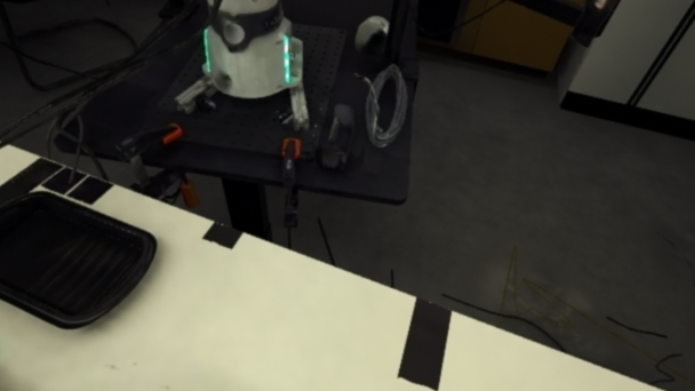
1. From where the camera is, is the surface at (152,86) the more distant one compared to the surface at (136,271)?
Yes.
2. Find the distance between the black roasting pan at (74,282) and the camera. Use cm.
55.2 cm.
3. How much distance lies between the black roasting pan at (74,282) and the surface at (655,316), point to point (cm)?
173.5 cm.
4. Estimate depth: the surface at (263,380). Use cm.
48.7 cm.
5. What distance separates the surface at (655,316) from the camera (cm)?
146.0 cm.
6. Say the depth of the surface at (496,250). Use cm.
160.7 cm.
